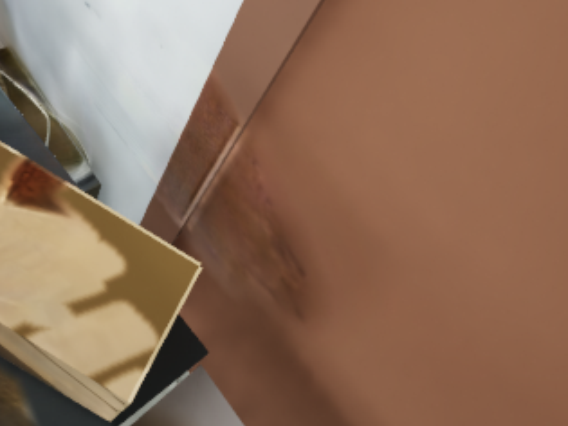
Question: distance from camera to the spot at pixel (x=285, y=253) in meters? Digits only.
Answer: 0.900

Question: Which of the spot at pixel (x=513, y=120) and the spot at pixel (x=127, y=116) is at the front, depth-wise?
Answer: spot at pixel (x=513, y=120)

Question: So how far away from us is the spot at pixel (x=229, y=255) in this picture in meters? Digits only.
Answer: 1.034

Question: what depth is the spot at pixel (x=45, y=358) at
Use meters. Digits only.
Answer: 0.580

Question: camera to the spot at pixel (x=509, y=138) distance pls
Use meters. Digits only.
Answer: 0.530

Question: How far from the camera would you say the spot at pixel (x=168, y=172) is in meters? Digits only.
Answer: 1.031

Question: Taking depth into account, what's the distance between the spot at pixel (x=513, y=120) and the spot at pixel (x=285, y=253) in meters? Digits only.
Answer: 0.460

